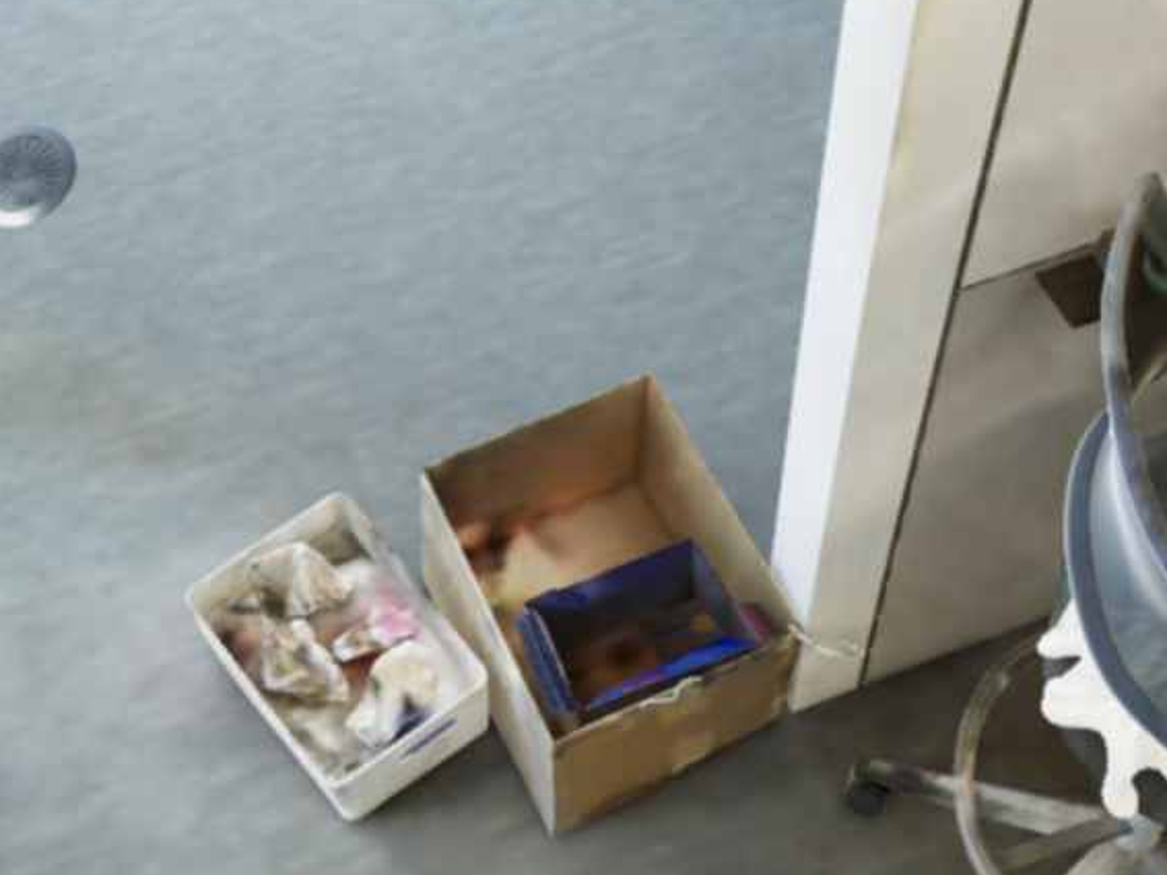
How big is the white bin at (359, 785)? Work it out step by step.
Physical size: about 40.7 cm
Edge pixels: (256, 543), (433, 767)
Apparent size = sqrt((433 - 256)^2 + (767 - 543)^2) = 285 px
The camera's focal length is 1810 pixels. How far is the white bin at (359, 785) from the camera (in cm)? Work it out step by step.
Distance = focal length * physical size / apparent size = 1810 * 40.7 / 285 = 258.5 cm
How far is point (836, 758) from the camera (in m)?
2.508
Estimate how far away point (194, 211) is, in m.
3.130
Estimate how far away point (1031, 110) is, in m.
1.603
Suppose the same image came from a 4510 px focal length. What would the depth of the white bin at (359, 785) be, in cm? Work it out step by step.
Distance = focal length * physical size / apparent size = 4510 * 40.7 / 285 = 644.1 cm
